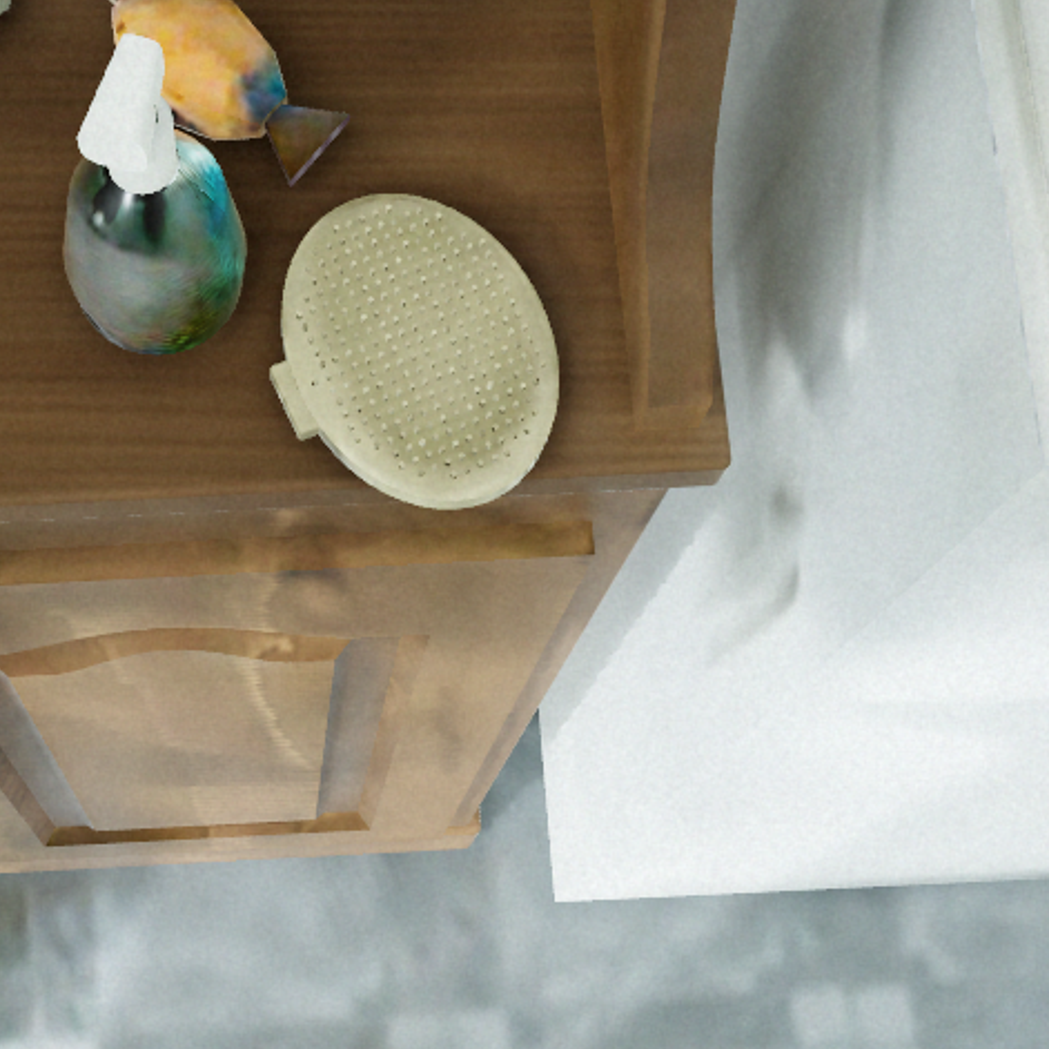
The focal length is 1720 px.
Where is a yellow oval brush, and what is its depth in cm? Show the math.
Position in the image: (439, 328)
Endpoints: (285, 284), (554, 418)
Size in the image = √((554 − 285)² + (418 − 284)²) = 301 px
Real size ≈ 10.5 cm
Depth = focal length × real size ÷ size in the image = 1720 × 10.5 ÷ 301 = 60.0 cm
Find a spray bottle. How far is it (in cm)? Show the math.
Position in the image: (185, 279)
Endpoints: (67, 273), (240, 222)
Size in the image = √((240 − 67)² + (273 − 222)²) = 180 px
Real size ≈ 6.2 cm
Depth = focal length × real size ÷ size in the image = 1720 × 6.2 ÷ 180 = 59.2 cm
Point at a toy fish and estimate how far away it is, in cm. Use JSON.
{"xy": [206, 76], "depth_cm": 59.8}
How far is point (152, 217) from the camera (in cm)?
54.7
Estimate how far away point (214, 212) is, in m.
0.560
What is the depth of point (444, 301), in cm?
60.2
